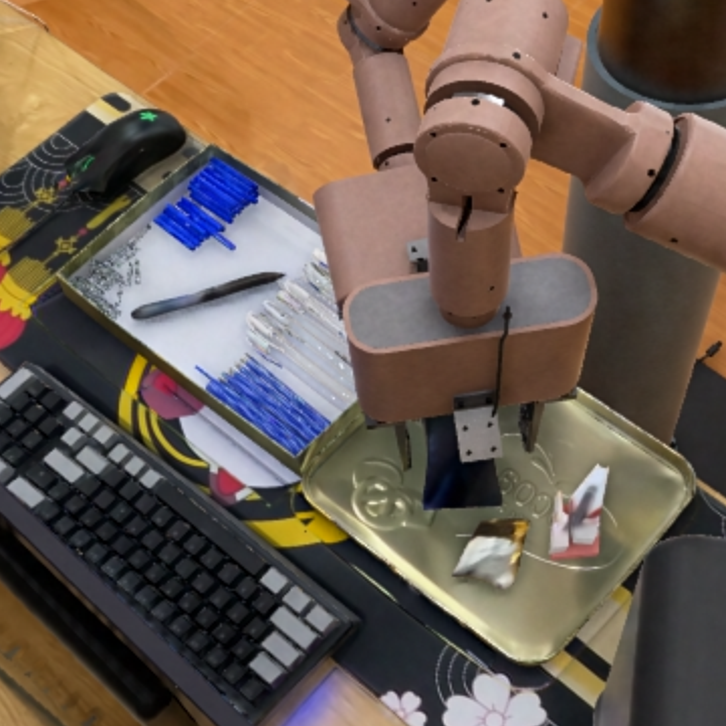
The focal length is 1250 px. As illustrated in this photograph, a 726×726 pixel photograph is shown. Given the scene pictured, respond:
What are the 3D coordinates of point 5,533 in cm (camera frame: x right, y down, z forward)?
(-20.5, 9.7, 70.1)

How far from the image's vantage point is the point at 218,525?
98.8 centimetres

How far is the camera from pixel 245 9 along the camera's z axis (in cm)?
247.8

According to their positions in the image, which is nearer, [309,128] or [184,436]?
[184,436]

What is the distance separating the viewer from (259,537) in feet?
3.319

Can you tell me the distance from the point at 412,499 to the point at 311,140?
1.354 m

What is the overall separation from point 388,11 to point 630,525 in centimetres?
44.7

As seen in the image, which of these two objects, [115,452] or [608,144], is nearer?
[608,144]

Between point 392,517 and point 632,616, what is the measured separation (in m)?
0.407

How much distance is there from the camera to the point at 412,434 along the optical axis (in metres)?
1.058

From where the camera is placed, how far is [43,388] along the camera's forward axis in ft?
3.516

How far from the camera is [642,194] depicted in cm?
66.0

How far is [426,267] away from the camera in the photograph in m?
0.939

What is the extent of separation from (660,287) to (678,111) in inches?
10.05

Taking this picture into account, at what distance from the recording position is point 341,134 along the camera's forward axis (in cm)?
227.5

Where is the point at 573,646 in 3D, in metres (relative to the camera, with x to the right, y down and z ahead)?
(0.158, 0.214, 0.948)

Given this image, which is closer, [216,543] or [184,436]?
[216,543]
